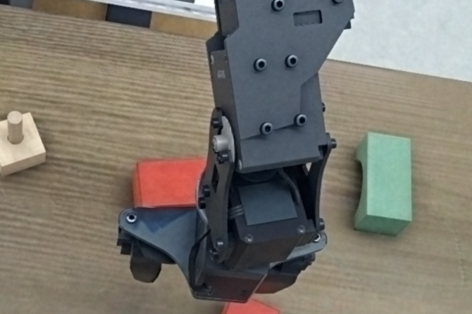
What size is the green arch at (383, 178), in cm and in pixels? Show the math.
Physical span ≈ 6.5 cm
Opposite edges: (382, 234), (384, 134)
Span in pixels = √((384 − 382)² + (234 − 134)²) = 100 px
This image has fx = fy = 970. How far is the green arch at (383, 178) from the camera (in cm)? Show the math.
Depth = focal length × physical span ÷ span in pixels = 970 × 6.5 ÷ 100 = 63.0 cm
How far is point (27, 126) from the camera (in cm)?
61.5
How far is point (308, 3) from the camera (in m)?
0.362
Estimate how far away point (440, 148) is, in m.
0.681
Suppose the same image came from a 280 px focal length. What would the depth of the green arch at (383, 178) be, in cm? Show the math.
Depth = focal length × physical span ÷ span in pixels = 280 × 6.5 ÷ 100 = 18.2 cm
